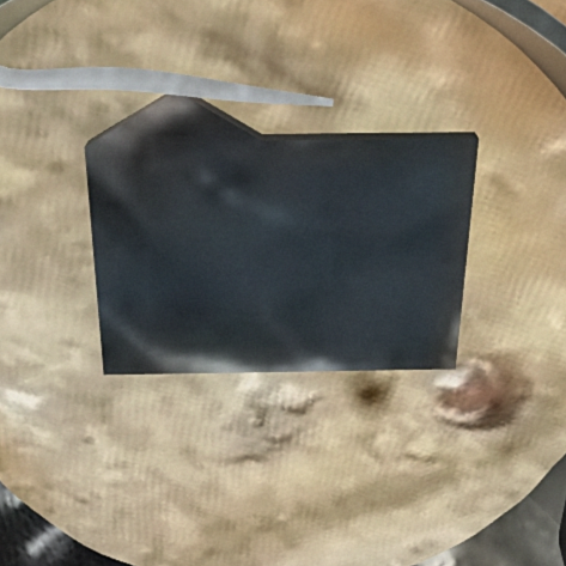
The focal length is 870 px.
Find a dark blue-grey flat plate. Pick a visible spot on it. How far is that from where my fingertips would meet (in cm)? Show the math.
Where the fingertips would meet: at (244, 502), depth ≈ 11.3 cm
Dark blue-grey flat plate: at (210, 288), depth ≈ 16.9 cm
Forward = object depth − fingertip depth = 16.9 − 11.3 = 5.6 cm
Right of the fingertips ≈ -1.0 cm
Down from the fingertips ≈ -2.4 cm
Total distance = √(forward² + right² + down²) = √(5.6² + (-1.0)² + (-2.4)²) = 6.2 cm
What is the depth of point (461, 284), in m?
0.169
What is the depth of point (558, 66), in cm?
15.0
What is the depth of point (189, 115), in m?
0.153
